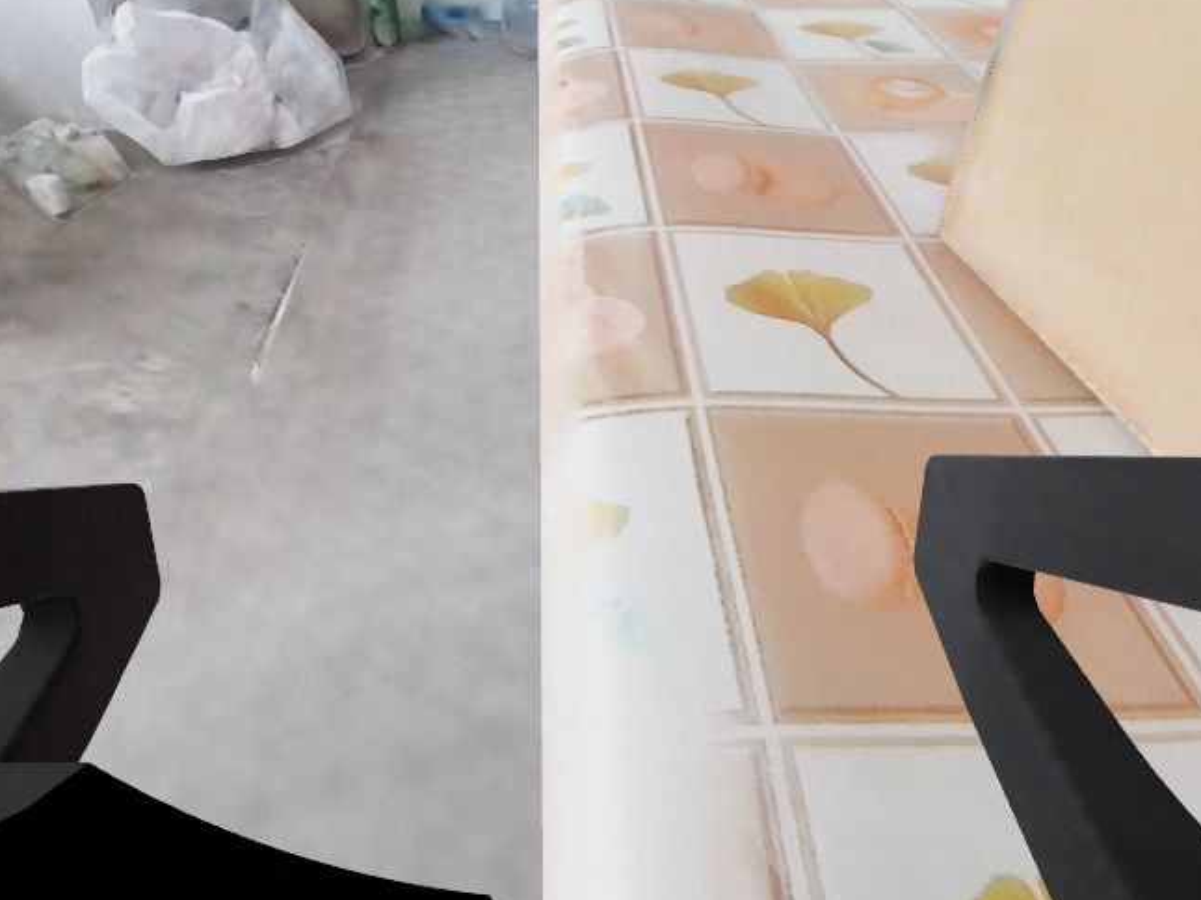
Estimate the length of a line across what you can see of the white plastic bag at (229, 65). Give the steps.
Physical span ≈ 35.7 cm
Endpoints: (139, 143), (294, 9)
Apparent span = √((294 - 139)² + (143 - 9)²) = 205 px
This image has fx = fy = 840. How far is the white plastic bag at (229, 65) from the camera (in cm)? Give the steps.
Depth = focal length × physical span / apparent span = 840 × 35.7 / 205 = 146.3 cm
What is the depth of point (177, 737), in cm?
68.5
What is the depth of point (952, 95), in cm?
46.0
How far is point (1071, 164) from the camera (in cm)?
26.5
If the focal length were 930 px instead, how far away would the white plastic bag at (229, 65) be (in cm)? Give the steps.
Depth = focal length × physical span / apparent span = 930 × 35.7 / 205 = 162.0 cm
